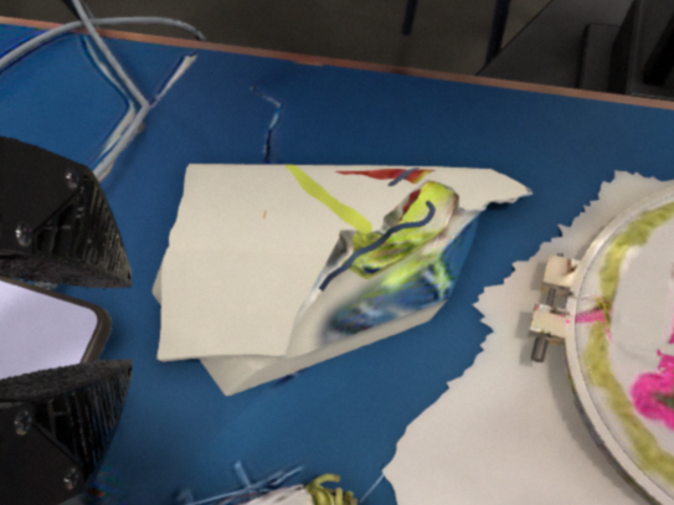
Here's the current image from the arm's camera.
- 50 centimeters — is the white charging cable @ (103, 168) closer than that to the camera?
- Yes
- Depth reading at point (220, 405)?
- 26.7 centimeters
- Tell me the distance from the camera to point (246, 299).
- 27.1 centimeters
- Looking at this photo, what's the depth of point (199, 150)?
- 31.6 centimeters
- Looking at this photo, what's the depth of point (132, 382)?
- 27.5 centimeters
- Not the pixel distance, the real one: how far is the white charging cable @ (103, 168) from point (535, 447)?
- 22.2 centimeters
- So how far is point (132, 382) from point (543, 297)?
- 18.7 centimeters
- Depth to point (246, 429), please.
- 26.2 centimeters
